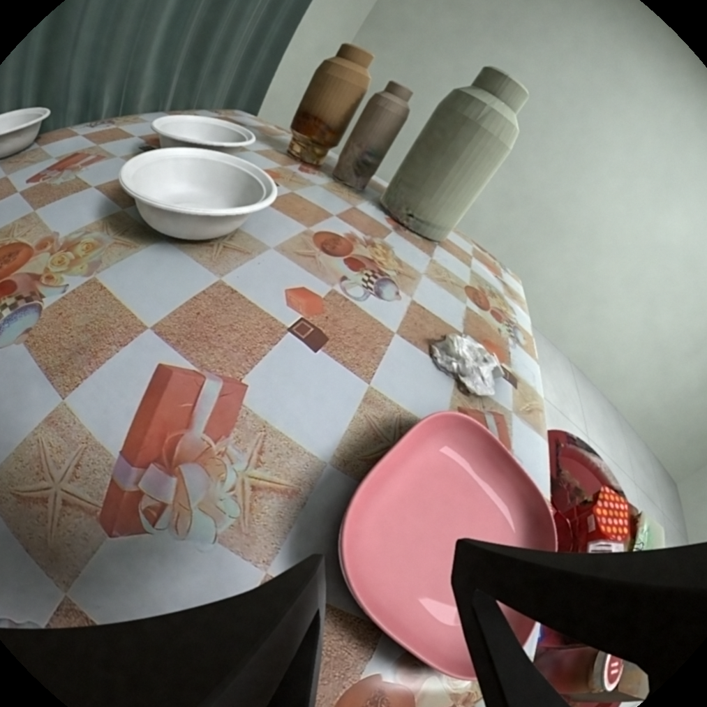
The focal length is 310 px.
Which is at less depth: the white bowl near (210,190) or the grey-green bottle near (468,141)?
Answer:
Looks like the white bowl.
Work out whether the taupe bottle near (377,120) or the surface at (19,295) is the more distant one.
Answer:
The taupe bottle near (377,120) is more distant.
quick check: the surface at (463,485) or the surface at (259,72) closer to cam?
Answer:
The surface at (463,485), I think.
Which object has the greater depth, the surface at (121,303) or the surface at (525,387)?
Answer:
It's the surface at (525,387).
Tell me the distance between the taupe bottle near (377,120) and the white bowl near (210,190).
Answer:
I'd say 10.8 in.
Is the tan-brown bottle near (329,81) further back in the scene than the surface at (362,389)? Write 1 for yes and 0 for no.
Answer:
1
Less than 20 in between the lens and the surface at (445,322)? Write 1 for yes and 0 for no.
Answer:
1
